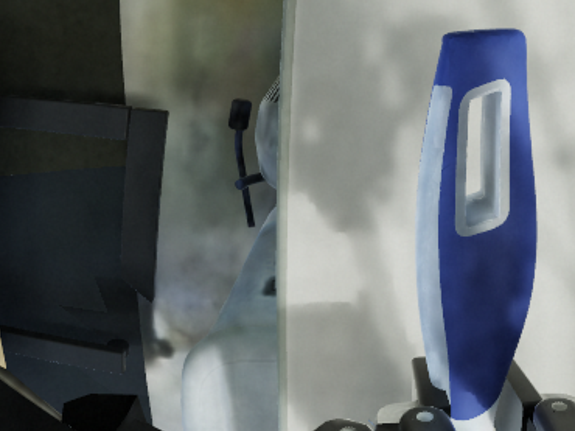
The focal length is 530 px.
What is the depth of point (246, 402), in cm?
59.1
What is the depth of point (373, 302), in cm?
24.3
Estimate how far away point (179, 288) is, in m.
1.178
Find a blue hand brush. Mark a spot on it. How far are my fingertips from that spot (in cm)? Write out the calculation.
Where the fingertips would meet: pixel (460, 383), depth ~ 16.6 cm
Blue hand brush: pixel (459, 294), depth ~ 12.1 cm
Ahead = object depth - fingertip depth = 12.1 - 16.6 = -4.5 cm
Right of the fingertips ~ -0.9 cm
Down from the fingertips ~ -3.1 cm
Total distance = sqrt(ahead**2 + right**2 + down**2) = sqrt((-4.5)**2 + (-0.9)**2 + (-3.1)**2) = 5.5 cm
